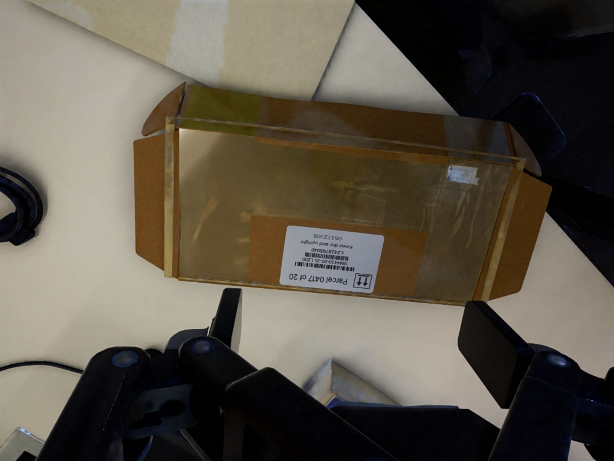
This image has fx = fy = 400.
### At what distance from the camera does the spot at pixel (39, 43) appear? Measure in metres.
0.304 metres

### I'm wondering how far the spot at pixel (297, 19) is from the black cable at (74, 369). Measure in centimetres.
37.4 centimetres

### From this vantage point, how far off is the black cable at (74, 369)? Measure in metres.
0.391 metres

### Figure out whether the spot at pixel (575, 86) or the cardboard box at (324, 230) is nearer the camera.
the cardboard box at (324, 230)

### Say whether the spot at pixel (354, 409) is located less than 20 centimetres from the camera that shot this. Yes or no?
yes

